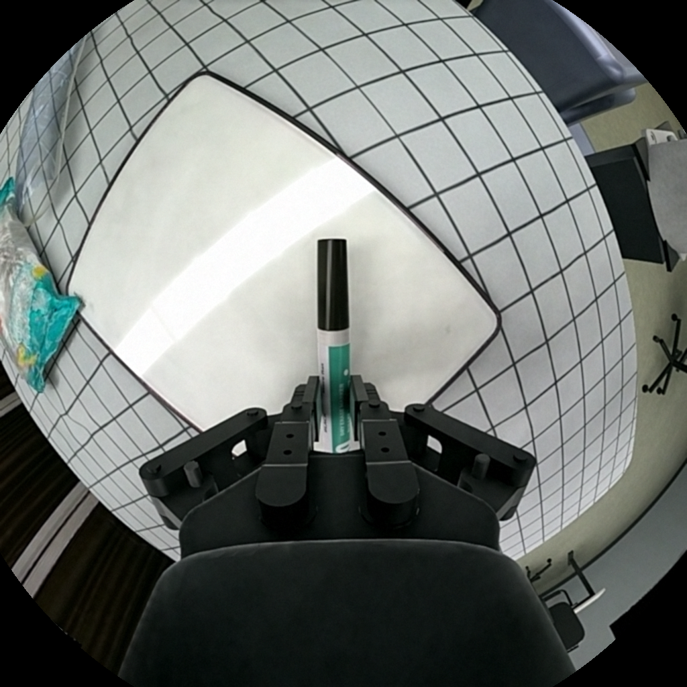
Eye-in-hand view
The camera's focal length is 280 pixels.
So how far away from us is pixel (317, 259) in this picture (inches)? Return JSON. -> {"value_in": 5.0}
Depth to pixel (49, 370), please. In inches, please. Return JSON. -> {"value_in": 7.3}
Please identify which of pixel (232, 170) and pixel (253, 439) is nearest the camera. Return JSON. -> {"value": "pixel (253, 439)"}
